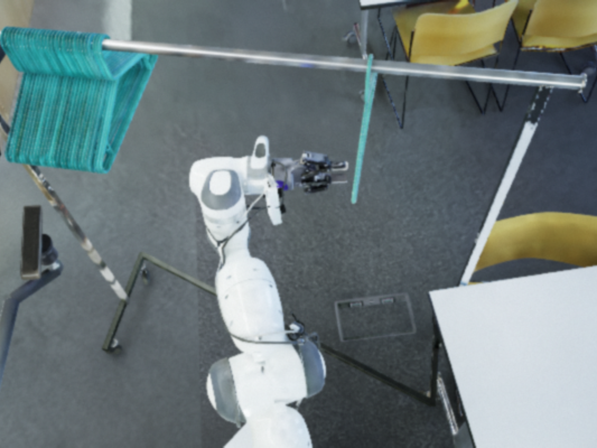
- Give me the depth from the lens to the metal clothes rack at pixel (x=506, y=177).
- about 1.34 m
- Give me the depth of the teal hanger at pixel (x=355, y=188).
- about 1.19 m
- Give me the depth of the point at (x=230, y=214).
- about 1.18 m
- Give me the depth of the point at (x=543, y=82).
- about 1.09 m
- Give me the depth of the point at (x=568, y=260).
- about 2.07 m
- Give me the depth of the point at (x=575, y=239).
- about 1.97 m
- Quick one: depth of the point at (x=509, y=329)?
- about 1.72 m
